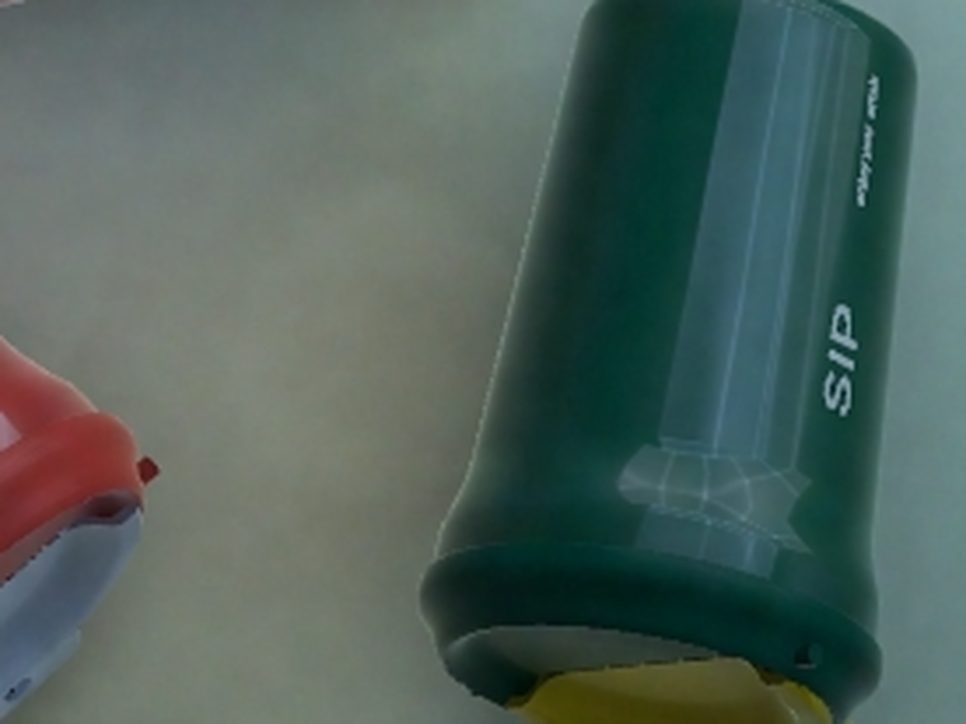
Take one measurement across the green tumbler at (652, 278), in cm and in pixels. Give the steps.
Actual size: about 7.2 cm
Edge pixels: (521, 254), (895, 325)
Apparent size = sqrt((895 - 521)^2 + (325 - 254)^2) = 381 px
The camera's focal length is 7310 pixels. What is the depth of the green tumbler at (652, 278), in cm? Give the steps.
Depth = focal length * actual size / apparent size = 7310 * 7.2 / 381 = 138.1 cm
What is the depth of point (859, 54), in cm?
139.7
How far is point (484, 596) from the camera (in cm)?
135.7
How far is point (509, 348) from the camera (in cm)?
138.9
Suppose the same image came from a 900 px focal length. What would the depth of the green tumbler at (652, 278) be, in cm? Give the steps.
Depth = focal length * actual size / apparent size = 900 * 7.2 / 381 = 17.0 cm
